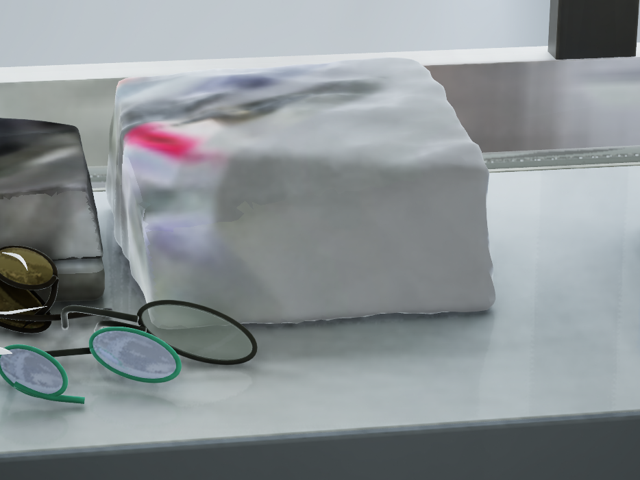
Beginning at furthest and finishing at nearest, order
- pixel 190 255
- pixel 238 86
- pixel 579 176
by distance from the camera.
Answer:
pixel 579 176
pixel 238 86
pixel 190 255

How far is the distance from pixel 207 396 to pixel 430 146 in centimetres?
28.8

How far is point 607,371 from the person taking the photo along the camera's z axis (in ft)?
5.943

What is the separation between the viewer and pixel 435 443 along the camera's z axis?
1719mm

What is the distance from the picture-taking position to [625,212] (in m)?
2.116

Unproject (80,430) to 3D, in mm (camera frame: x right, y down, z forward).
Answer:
(-155, 124, 1704)

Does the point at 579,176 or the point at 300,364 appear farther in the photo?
the point at 579,176

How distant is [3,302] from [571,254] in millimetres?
450

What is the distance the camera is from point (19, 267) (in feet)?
6.092

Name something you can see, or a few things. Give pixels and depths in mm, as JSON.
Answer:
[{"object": "green sunglasses", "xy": [136, 352], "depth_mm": 1765}, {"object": "black glasses", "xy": [186, 331], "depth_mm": 1804}]

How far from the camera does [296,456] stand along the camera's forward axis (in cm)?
170.2

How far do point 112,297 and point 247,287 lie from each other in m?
0.115

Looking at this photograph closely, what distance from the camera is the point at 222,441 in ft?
5.553

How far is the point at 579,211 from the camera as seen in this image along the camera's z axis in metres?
2.116

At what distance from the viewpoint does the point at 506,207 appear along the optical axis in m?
2.123

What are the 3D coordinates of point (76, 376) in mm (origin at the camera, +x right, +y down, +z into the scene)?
(-166, 93, 1786)

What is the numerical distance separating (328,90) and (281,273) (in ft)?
0.669

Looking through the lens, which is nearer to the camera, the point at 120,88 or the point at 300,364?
the point at 300,364
